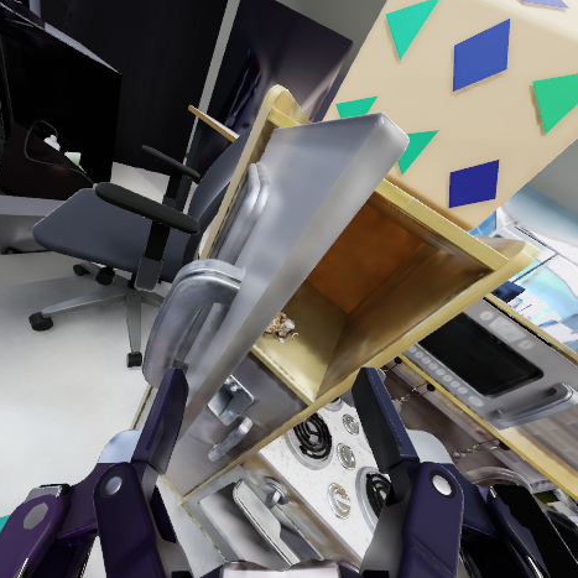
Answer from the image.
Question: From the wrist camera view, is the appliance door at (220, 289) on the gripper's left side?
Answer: yes

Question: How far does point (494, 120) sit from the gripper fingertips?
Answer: 24.6 cm

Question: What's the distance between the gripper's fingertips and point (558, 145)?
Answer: 25.4 cm

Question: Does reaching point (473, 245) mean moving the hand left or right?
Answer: right

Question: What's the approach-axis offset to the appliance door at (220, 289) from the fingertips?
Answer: 0.6 cm

